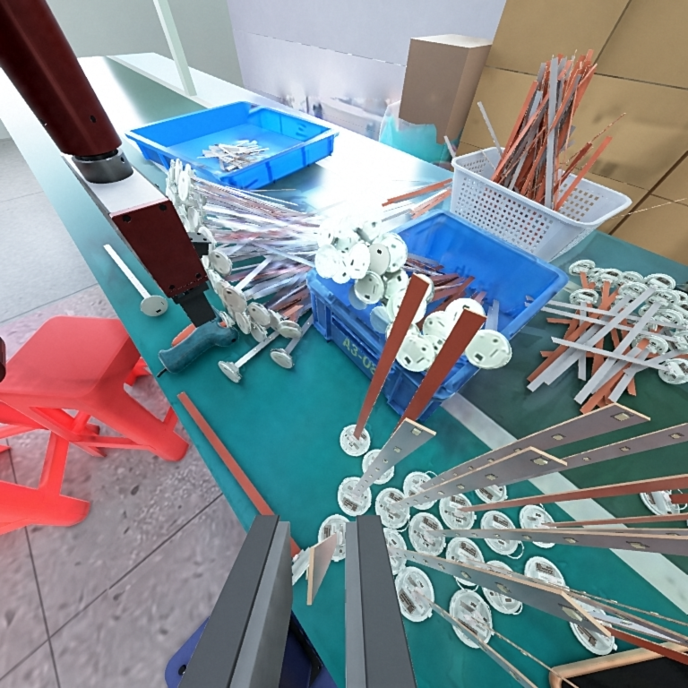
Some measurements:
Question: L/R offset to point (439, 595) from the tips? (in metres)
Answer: 0.109 right

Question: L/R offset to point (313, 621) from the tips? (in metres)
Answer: 0.024 left

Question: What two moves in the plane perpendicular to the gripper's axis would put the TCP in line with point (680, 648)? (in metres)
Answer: 0.333 right, 0.260 down

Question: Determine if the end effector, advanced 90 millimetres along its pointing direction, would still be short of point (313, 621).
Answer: yes

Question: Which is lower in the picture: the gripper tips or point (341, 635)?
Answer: point (341, 635)

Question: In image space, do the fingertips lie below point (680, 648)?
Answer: no

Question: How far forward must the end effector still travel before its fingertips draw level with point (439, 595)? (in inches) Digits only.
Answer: 6.4

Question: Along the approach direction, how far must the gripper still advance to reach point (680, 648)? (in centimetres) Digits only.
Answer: 13.3

